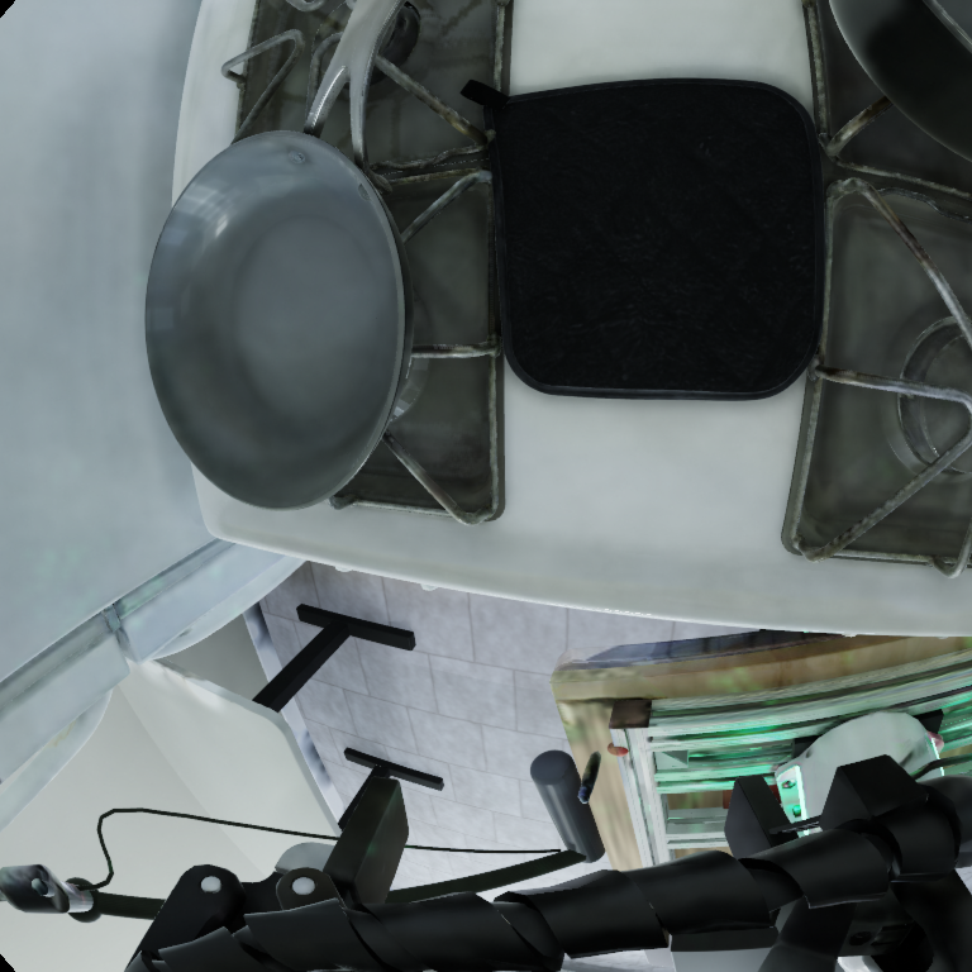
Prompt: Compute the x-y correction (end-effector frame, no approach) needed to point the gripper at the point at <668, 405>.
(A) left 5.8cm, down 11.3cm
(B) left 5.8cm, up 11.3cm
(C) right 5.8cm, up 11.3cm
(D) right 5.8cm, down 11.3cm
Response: C

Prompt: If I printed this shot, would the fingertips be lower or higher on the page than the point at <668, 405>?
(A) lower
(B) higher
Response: A

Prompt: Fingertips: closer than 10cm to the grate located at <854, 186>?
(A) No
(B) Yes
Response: A

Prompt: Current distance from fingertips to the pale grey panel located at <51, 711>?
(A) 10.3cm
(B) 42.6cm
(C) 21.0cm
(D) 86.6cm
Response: B

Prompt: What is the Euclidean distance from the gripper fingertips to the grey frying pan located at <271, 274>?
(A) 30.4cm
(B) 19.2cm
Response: A

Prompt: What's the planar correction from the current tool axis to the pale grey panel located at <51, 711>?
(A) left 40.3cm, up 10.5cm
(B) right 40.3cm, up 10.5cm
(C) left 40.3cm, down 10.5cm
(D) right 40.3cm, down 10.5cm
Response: C

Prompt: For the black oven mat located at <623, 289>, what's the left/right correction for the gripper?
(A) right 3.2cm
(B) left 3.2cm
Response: A

